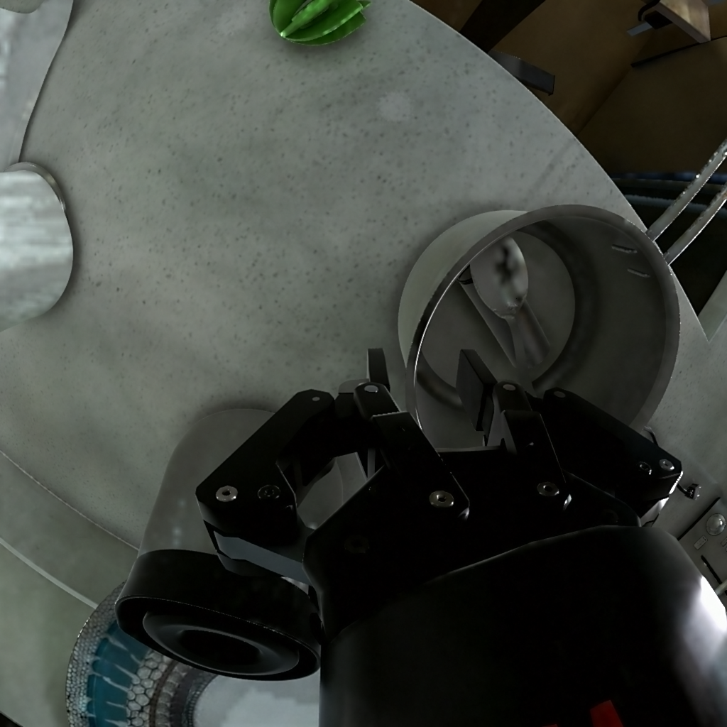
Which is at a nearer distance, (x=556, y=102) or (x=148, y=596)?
(x=148, y=596)

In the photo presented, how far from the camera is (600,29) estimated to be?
751 mm

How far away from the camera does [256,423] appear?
0.866 feet

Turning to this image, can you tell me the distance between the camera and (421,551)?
0.067m

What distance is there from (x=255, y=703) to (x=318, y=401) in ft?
1.223

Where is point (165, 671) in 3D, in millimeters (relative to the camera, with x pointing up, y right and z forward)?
(-297, -190, 231)

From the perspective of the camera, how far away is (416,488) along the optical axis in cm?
7.5

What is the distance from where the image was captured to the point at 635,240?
144mm

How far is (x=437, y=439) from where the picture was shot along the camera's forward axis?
212mm

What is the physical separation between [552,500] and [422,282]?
0.488ft

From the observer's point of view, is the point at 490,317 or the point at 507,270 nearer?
the point at 507,270

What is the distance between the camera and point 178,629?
0.154m

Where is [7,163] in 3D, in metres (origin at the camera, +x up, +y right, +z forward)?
(0.180, -0.320, 0.185)

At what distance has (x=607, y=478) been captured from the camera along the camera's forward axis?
10.5 cm

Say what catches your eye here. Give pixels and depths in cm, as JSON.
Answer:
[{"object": "metal spoon", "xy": [493, 270], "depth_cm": 18.5}]

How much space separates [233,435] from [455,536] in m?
0.211

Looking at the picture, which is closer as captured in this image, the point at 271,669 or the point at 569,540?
the point at 569,540

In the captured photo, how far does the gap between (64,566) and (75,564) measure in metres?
0.016
